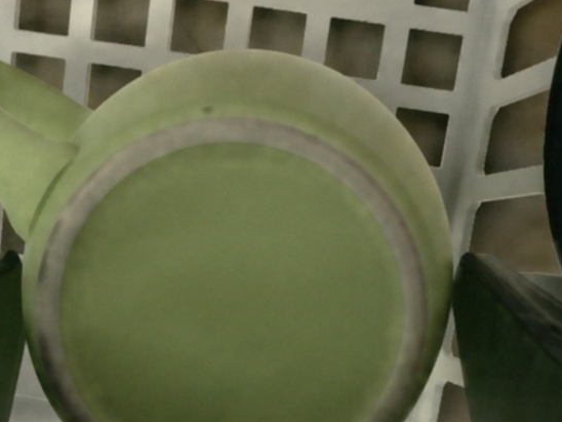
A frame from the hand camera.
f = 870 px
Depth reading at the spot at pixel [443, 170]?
about 228 mm
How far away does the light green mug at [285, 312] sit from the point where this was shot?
about 125 mm
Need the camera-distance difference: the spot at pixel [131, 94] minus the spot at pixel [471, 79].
about -83 mm
